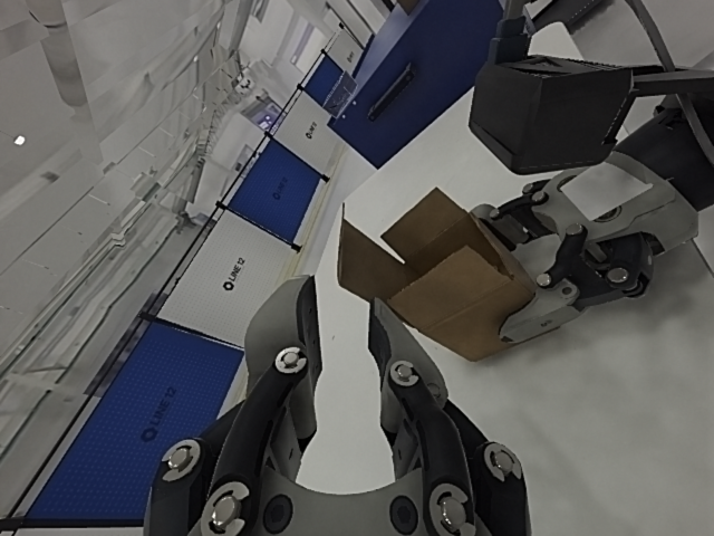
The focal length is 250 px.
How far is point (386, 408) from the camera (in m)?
0.086
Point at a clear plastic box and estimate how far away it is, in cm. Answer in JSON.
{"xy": [341, 94], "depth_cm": 64.7}
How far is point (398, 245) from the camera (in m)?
0.239
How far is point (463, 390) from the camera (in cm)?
22.5
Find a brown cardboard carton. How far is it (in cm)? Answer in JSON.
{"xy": [461, 300], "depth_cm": 16.7}
